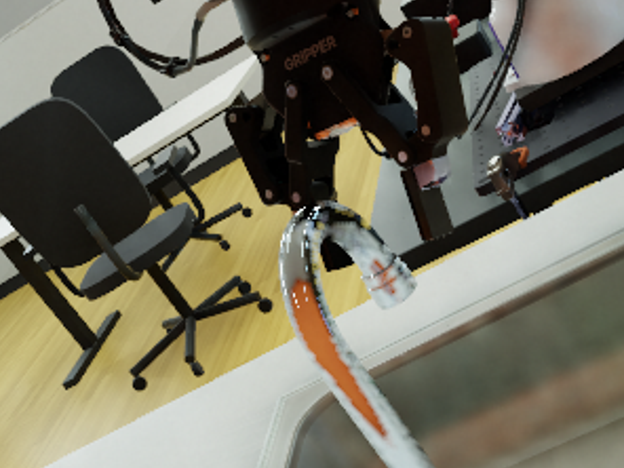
> How far back from the lens is the faucet spout near (302, 281) in centimeters? Just the number.
43.9
> How far back from the lens is the point at (587, 144) in centimeters? Just the number.
106.2
> How far back from the lens is the point at (525, 405) in centimeters? Just the number.
85.8
> How far back from the lens is the point at (262, 24) in centimeters? Just the number.
51.4
> How far back from the lens is the point at (589, 201) in centimeters? Just the number.
90.8
> How far back from the lens is the point at (622, 393) in centimeters? Just the number.
82.2
> Checking: how far is the point at (410, 439) from my camera right now in centimeters? Just the number.
45.4
> How far into the scene is the point at (338, 266), counting from the camera in centimeters? Just the number.
55.0
